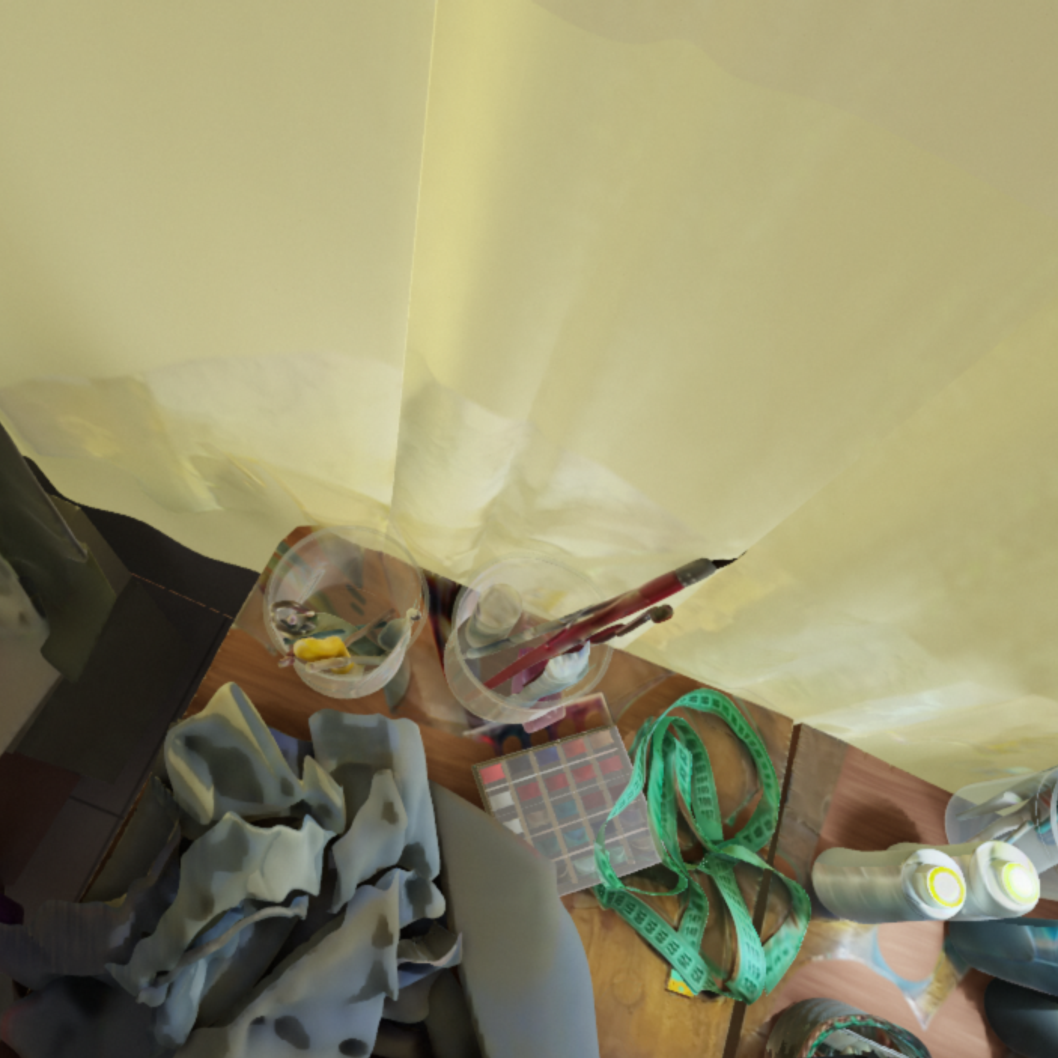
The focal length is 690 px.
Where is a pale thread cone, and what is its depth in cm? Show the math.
Pixel: (855, 876)
Endpoints: (812, 885), (965, 887)
Span in the image = √((965 - 812)² + (887 - 885)²) = 153 px
Actual span ≈ 11.3 cm
Depth = focal length × actual span / span in the image = 690 × 11.3 / 153 = 51.0 cm
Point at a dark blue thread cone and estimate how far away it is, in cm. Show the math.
Pixel: (1049, 959)
Endpoints: (1030, 988), (1048, 919)
Span in the image = √((1048 - 1030)² + (988 - 919)²) = 71 px
Actual span ≈ 5.3 cm
Depth = focal length × actual span / span in the image = 690 × 5.3 / 71 = 51.5 cm
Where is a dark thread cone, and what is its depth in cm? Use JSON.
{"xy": [1025, 1028], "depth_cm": 51.8}
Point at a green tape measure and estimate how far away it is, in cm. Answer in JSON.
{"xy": [688, 774], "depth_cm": 58.5}
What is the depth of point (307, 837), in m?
0.446
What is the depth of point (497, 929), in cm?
47.9
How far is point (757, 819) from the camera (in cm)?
58.4
